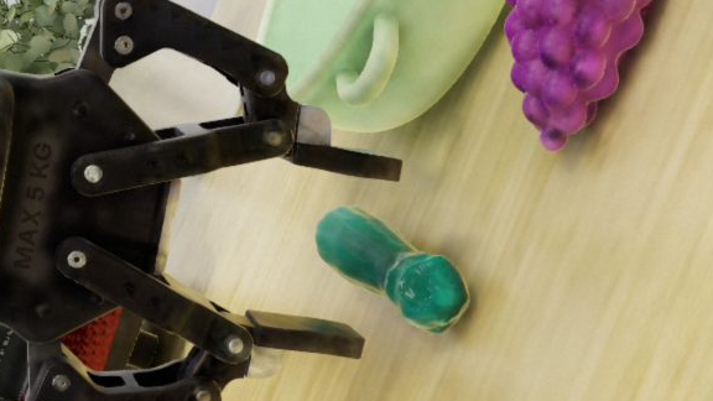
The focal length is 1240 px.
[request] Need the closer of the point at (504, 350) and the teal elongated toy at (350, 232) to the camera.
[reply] The point at (504, 350).
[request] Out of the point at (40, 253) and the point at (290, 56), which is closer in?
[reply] The point at (40, 253).
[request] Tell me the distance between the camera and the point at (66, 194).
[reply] Roughly 36.7 cm.
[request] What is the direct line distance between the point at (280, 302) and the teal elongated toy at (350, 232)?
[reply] Roughly 13.0 cm.
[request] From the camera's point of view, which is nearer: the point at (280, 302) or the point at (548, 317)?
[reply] The point at (548, 317).
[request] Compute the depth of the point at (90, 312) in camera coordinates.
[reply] Roughly 37.6 cm.
